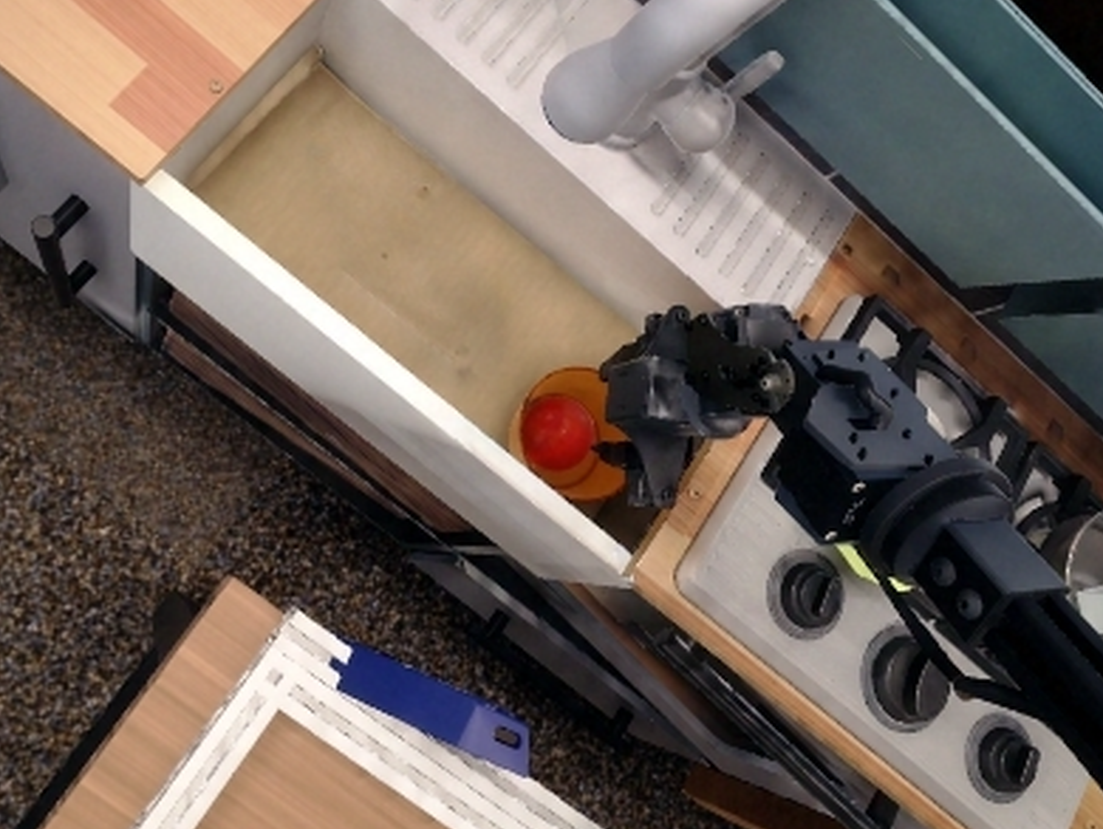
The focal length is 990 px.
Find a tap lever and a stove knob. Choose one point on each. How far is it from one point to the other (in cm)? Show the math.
Tap lever: pixel (688, 134), depth: about 52.4 cm
Stove knob: pixel (801, 584), depth: about 53.1 cm
Offset across the image: about 24.8 cm
Depth offset = 53.1 - 52.4 = 0.7 cm
Straight-line distance = sqrt(offset across the image^2 + depth offset^2) = sqrt(24.8^2 + 0.7^2) = 24.8 cm
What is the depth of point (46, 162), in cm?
58.6
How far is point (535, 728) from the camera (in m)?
1.044
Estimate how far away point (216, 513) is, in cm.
97.6
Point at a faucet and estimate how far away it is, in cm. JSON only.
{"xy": [606, 72], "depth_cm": 36.0}
